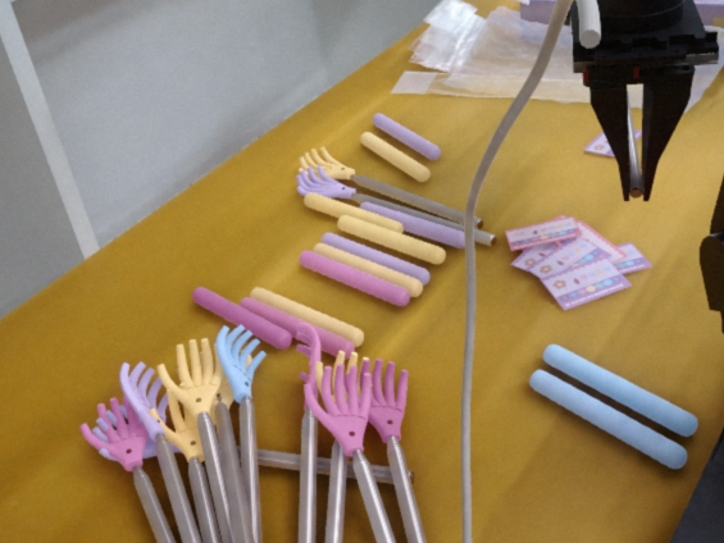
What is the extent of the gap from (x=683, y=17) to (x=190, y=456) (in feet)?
1.27

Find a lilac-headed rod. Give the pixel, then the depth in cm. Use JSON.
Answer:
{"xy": [174, 491], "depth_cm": 50.7}

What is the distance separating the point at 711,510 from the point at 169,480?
0.939 feet

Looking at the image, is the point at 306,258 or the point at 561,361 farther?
the point at 306,258

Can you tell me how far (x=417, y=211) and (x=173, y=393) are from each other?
262 mm

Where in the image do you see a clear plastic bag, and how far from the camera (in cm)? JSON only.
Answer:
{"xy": [445, 85], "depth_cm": 90.7}

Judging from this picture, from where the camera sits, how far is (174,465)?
1.720ft

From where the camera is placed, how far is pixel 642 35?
1.716 ft

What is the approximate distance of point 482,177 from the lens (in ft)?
1.12

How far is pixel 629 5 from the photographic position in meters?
0.52

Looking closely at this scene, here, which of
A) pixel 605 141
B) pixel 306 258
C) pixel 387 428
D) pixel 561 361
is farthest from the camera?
pixel 605 141

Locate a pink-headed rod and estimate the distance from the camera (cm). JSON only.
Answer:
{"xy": [336, 421], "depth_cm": 51.9}

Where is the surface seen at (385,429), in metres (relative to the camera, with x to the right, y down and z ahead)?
(0.013, 0.090, 0.522)

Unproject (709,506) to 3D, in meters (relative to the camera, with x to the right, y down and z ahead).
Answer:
(0.167, 0.113, 0.438)

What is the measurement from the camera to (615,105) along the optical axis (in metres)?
0.53

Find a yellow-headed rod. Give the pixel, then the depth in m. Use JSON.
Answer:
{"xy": [197, 397], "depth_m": 0.557}

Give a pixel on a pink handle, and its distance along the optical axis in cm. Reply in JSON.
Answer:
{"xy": [214, 304], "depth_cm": 66.3}

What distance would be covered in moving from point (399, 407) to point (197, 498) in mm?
127

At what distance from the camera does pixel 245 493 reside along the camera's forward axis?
0.50 meters

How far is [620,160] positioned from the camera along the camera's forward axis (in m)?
0.55

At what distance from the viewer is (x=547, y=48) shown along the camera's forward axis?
27.8 centimetres

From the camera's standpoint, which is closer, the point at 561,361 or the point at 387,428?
the point at 387,428
